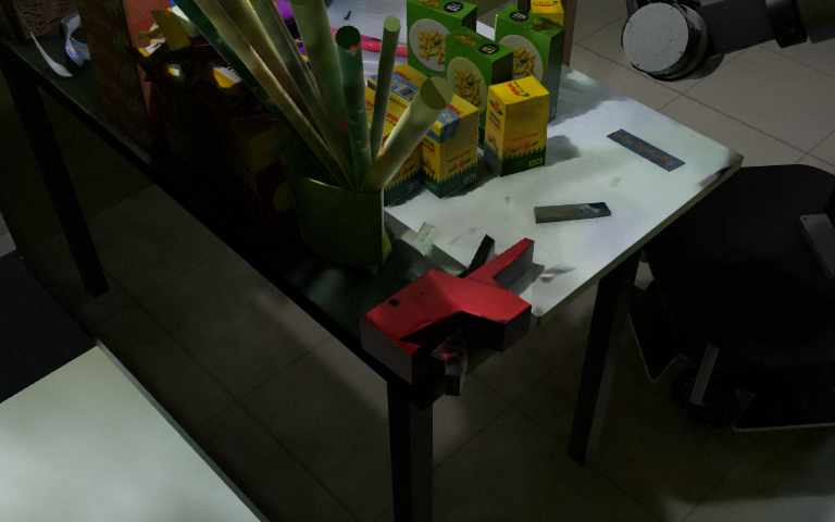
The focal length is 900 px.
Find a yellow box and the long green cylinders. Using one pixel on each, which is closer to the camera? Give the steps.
Yellow box: pixel (505, 116), depth ≈ 114.7 cm
Long green cylinders: pixel (418, 127), depth ≈ 73.5 cm
Depths: 73.5 < 114.7
Closer to the camera: long green cylinders
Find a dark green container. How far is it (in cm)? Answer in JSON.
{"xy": [359, 226], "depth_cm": 104.0}
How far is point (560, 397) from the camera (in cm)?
186.9
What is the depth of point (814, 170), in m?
1.892
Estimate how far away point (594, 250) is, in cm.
111.3
